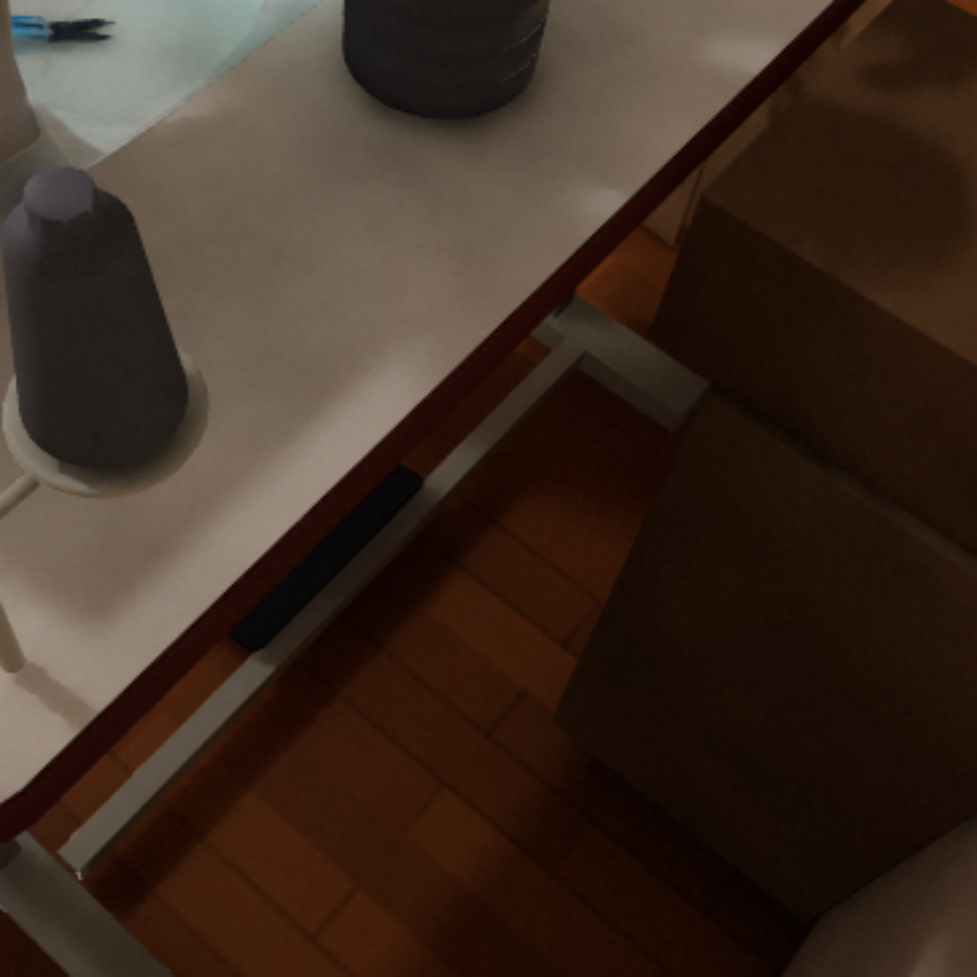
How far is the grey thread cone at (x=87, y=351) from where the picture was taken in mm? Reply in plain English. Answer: The grey thread cone at (x=87, y=351) lies at roughly 472 mm from the camera.
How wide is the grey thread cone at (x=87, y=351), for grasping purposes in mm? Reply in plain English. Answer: The real width of the grey thread cone at (x=87, y=351) is roughly 54 mm.
